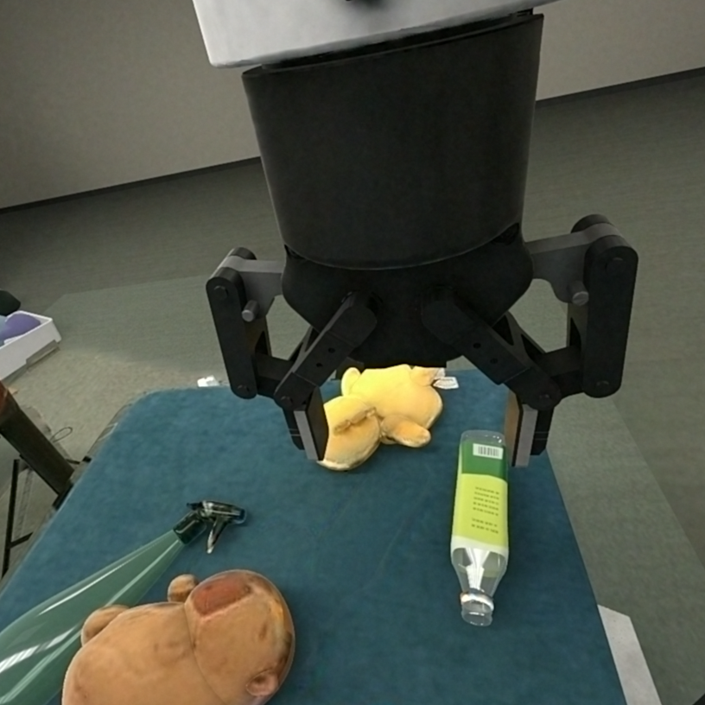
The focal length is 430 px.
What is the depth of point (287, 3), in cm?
7.6
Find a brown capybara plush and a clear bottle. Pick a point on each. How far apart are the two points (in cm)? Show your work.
Brown capybara plush: at (220, 651), depth ≈ 36.4 cm
Clear bottle: at (484, 533), depth ≈ 42.9 cm
Offset in the image plane ≈ 25.6 cm
Depth offset = 42.9 − 36.4 = 6.5 cm
Distance = √(offset in the image plane² + depth offset²) = √(25.6² + 6.5²) = 26.4 cm
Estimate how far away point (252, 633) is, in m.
0.373
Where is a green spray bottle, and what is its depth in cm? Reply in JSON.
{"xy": [38, 668], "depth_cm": 40.9}
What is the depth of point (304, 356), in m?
0.164
